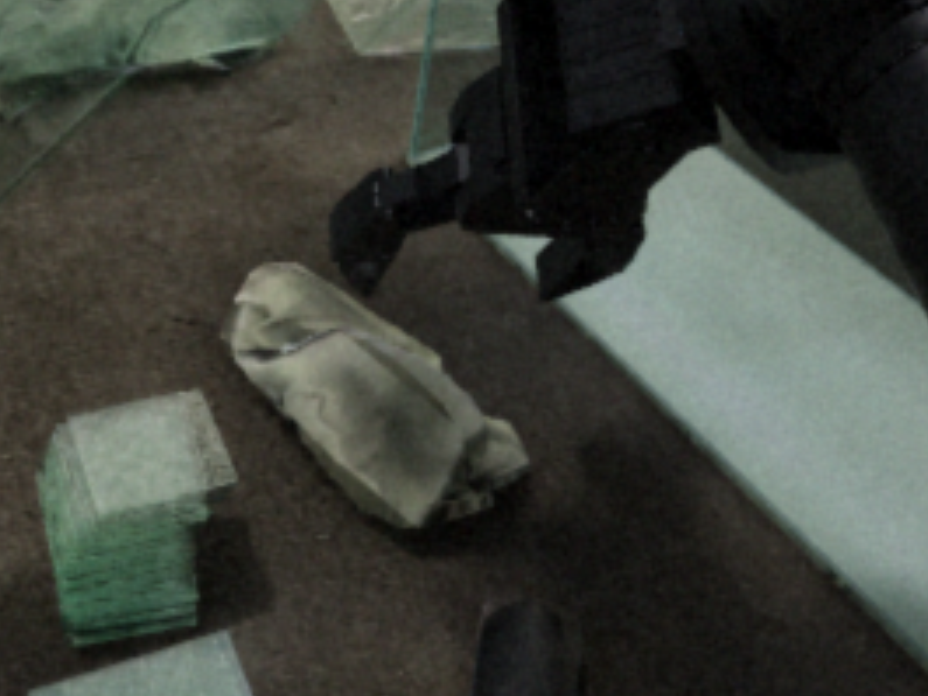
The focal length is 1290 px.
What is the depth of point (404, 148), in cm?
104.2
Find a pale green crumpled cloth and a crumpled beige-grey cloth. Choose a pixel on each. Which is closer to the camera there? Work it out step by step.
Pale green crumpled cloth: pixel (204, 15), depth ≈ 112.0 cm
Crumpled beige-grey cloth: pixel (351, 354), depth ≈ 75.4 cm
Depths: 75.4 < 112.0
Answer: crumpled beige-grey cloth
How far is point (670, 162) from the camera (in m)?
0.464
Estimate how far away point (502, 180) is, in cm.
52.4
